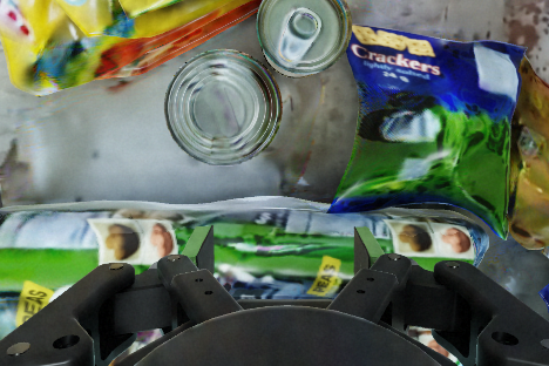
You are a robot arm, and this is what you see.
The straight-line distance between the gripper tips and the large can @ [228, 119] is 9 centimetres.
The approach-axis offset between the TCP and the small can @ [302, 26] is 6 centimetres.
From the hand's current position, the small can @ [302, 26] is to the right.
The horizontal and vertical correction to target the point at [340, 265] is 3 centimetres to the right and 3 centimetres down.
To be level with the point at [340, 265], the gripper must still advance 5 centimetres.
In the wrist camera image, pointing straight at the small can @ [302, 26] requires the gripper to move up.
